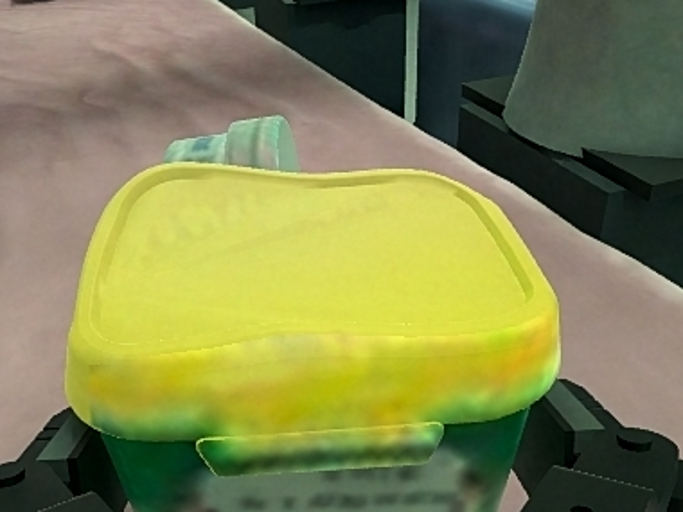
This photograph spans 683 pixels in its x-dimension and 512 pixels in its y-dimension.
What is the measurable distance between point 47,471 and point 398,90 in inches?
30.40

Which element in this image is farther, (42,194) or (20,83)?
(20,83)

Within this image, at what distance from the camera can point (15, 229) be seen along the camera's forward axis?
0.318 metres

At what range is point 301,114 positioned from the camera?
0.437 m

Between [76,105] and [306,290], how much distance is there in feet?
1.323

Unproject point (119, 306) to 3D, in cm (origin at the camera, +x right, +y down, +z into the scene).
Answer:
(-3.9, 0.9, 11.9)

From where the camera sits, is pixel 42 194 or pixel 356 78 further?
pixel 356 78

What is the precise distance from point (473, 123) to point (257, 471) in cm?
35.7

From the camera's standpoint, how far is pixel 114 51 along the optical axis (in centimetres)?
58.2

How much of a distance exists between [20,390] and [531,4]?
485mm

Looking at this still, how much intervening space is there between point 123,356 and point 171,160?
17.1cm

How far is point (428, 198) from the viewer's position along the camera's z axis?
15.8 cm

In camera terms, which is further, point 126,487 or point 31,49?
point 31,49

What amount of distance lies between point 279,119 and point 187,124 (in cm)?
17.2

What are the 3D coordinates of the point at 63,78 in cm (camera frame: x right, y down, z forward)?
(-21.2, -13.5, 52.6)

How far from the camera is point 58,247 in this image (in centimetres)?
30.3

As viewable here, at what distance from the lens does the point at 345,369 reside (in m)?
0.105

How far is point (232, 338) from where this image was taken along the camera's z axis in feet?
0.341

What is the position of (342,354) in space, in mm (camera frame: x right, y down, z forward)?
(0, 15, 104)

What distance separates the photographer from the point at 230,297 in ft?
0.397

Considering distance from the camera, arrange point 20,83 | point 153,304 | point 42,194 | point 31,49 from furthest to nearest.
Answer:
point 31,49 > point 20,83 > point 42,194 > point 153,304

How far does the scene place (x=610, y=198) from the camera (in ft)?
1.101

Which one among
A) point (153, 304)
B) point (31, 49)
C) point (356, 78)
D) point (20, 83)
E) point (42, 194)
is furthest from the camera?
point (356, 78)
